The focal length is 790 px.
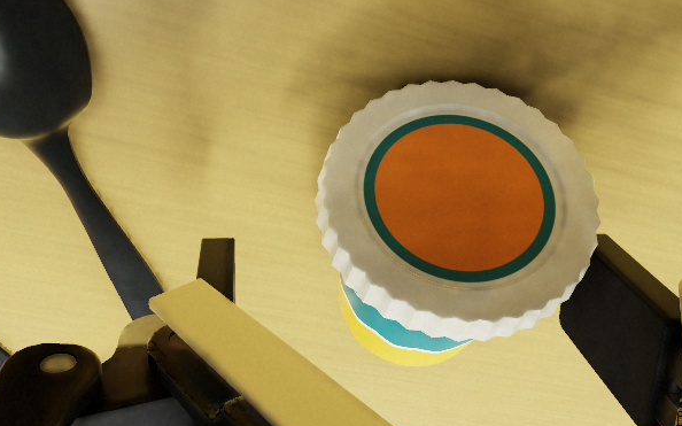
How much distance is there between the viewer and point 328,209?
5.72 inches

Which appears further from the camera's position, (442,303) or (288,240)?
(288,240)

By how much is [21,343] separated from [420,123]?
6.26 inches

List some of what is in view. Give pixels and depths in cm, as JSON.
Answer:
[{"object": "black plastic spoon", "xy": [2, 78], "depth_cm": 13.6}]

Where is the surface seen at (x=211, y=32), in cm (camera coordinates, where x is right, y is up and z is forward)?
(-2.5, 3.4, 14.7)

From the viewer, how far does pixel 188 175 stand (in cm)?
18.2

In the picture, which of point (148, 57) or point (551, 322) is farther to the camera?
point (551, 322)

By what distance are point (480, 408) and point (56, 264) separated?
17.5 cm

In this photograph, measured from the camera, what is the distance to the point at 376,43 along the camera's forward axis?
0.504 ft

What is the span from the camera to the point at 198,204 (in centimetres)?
19.1

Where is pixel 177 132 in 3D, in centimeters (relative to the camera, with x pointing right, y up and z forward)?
(-3.6, 1.8, 16.9)

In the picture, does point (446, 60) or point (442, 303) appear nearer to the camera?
point (442, 303)

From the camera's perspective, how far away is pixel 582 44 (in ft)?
0.522

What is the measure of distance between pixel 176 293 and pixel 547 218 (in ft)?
0.236

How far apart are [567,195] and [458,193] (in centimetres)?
2.0

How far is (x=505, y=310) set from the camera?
0.457 ft

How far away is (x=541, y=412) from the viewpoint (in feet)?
1.038

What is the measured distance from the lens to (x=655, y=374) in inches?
5.39
